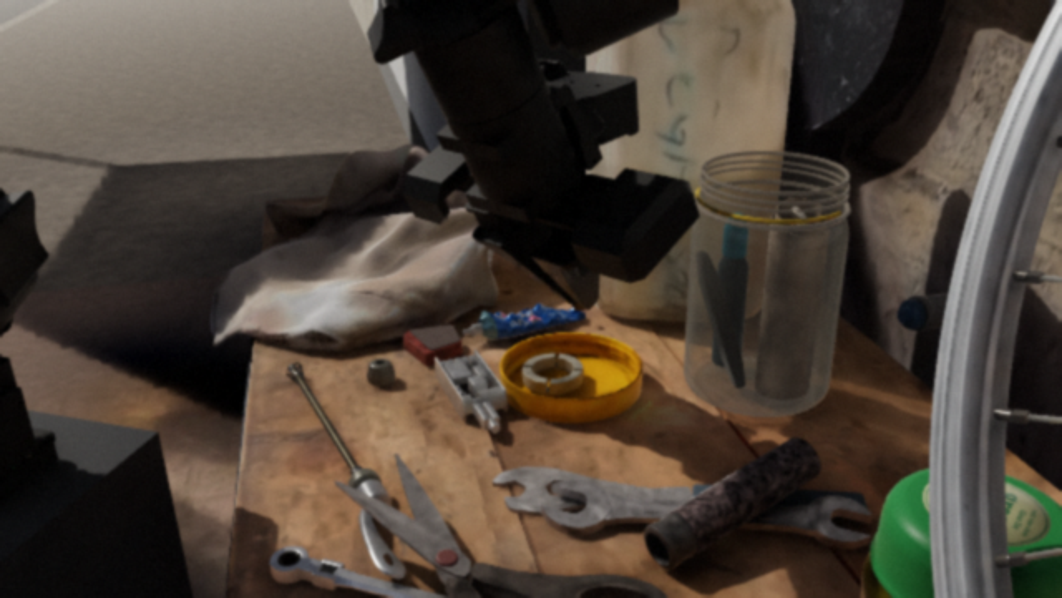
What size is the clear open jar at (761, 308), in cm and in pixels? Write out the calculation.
Real span ≈ 16.5 cm
Edge pixels: (750, 415), (779, 151)
Span in the image = √((779 - 750)² + (415 - 151)²) = 266 px
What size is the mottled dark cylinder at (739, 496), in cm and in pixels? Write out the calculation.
Real span ≈ 10.0 cm
Edge pixels: (650, 553), (814, 450)
Span in the image = √((814 - 650)² + (553 - 450)²) = 194 px
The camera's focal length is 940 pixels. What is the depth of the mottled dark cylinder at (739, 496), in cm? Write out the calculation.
Distance = focal length · real span / span in the image = 940 · 10.0 / 194 = 48.5 cm
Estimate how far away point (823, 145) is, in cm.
86.2
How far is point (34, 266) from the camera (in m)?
0.50
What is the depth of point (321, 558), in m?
0.46
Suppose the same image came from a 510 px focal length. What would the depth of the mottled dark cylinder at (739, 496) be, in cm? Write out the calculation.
Distance = focal length · real span / span in the image = 510 · 10.0 / 194 = 26.3 cm
